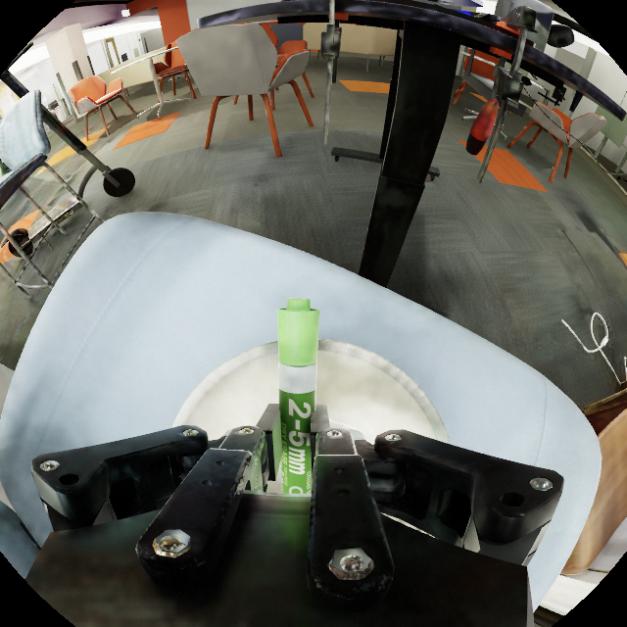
d(pixel 394,339, the grey chair @ 208,55) = 159.1 centimetres
Euclidean pixel 494,190–pixel 315,424 = 186.7 centimetres
measured distance pixel 392,237 to pixel 255,157 = 126.0 centimetres
farther object (pixel 140,426 | the grey chair @ 208,55) = the grey chair @ 208,55
straight-line distance pixel 612,311 to pixel 140,426 = 207.3 centimetres
more distant: pixel 394,339 or pixel 612,311 = pixel 612,311
nearer the camera, pixel 392,237 or pixel 255,157 = pixel 392,237
pixel 315,424 distance to camera = 9.7 centimetres
